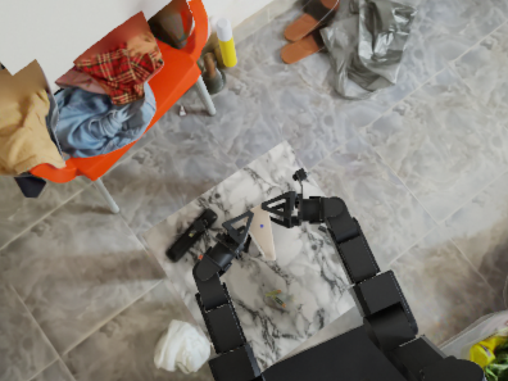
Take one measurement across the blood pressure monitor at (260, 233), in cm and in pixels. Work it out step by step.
Physical size ≈ 13.2 cm
Opposite edges: (256, 205), (265, 258)
Apparent size = √((265 − 256)² + (258 − 205)²) = 54 px
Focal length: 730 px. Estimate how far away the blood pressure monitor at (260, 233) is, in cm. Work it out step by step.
Distance = focal length × physical size ÷ apparent size = 730 × 13.2 ÷ 54 = 178.4 cm
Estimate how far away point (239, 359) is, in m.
1.685
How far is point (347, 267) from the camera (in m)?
1.764
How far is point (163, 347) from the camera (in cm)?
219.7
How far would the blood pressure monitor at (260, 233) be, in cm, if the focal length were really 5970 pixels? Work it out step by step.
Distance = focal length × physical size ÷ apparent size = 5970 × 13.2 ÷ 54 = 1459.3 cm
